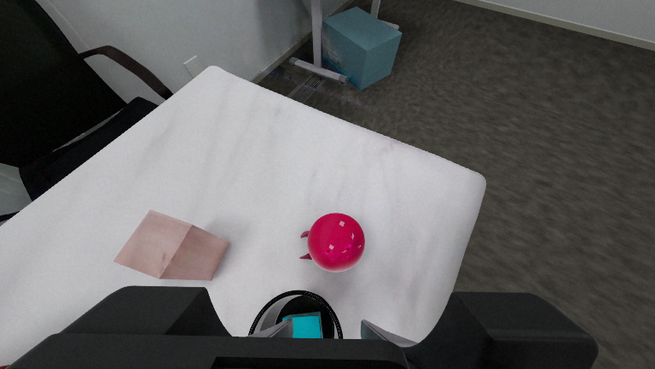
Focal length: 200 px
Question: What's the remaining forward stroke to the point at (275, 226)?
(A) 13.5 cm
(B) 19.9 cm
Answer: (B)

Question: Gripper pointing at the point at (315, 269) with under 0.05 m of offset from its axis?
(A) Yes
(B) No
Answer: (B)

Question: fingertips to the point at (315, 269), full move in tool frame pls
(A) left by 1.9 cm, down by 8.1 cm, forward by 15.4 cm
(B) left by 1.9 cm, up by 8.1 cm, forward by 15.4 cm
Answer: (A)

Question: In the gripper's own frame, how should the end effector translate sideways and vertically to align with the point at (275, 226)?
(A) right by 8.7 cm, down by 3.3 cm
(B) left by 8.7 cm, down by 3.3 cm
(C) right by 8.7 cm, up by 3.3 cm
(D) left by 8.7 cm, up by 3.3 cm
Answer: (B)

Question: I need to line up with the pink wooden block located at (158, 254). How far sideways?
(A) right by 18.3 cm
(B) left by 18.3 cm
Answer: (B)

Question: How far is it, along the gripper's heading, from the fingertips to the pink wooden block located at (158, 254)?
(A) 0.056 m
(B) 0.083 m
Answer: (B)

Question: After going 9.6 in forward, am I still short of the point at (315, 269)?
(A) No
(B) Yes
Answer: (A)

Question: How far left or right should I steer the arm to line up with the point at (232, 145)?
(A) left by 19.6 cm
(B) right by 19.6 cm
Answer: (A)

